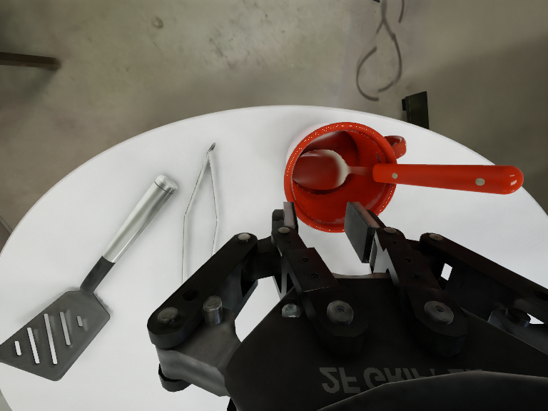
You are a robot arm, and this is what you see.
Where along the depth axis is the red spoon seen at (322, 169), counting from the camera?
Approximately 271 millimetres.

Where along the depth axis is the slotted spatula seen at (89, 314), counting from the camera?
Approximately 341 millimetres.

Where along the depth axis is the spot at pixel (419, 349), counting from the camera?
Approximately 68 millimetres.

